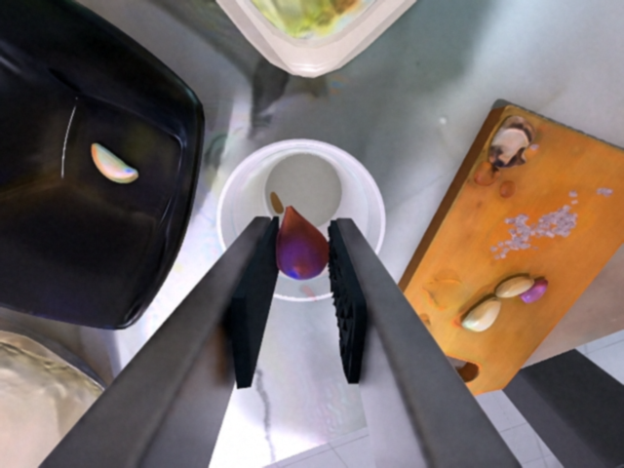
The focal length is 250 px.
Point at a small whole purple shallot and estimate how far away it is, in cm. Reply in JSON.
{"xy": [299, 257], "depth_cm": 8.2}
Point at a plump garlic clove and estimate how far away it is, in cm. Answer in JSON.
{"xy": [487, 311], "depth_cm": 18.9}
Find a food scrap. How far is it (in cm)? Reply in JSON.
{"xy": [517, 142], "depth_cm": 15.1}
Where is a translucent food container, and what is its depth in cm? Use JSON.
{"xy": [358, 35], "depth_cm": 7.9}
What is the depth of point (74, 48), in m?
0.113
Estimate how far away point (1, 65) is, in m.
0.124
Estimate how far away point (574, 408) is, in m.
0.437
